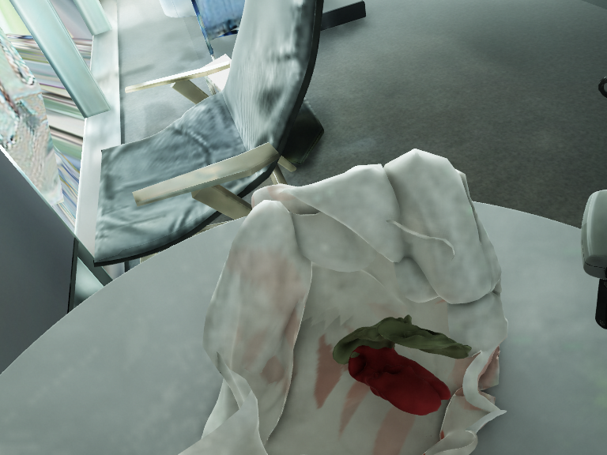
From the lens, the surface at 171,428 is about 0.49 metres away.
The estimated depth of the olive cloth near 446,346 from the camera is 0.35 metres.
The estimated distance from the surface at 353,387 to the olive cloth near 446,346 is 0.16 metres.
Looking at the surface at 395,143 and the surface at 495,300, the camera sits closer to the surface at 495,300.
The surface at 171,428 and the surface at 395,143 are 1.68 metres apart.
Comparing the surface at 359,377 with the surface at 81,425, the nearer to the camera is the surface at 359,377.
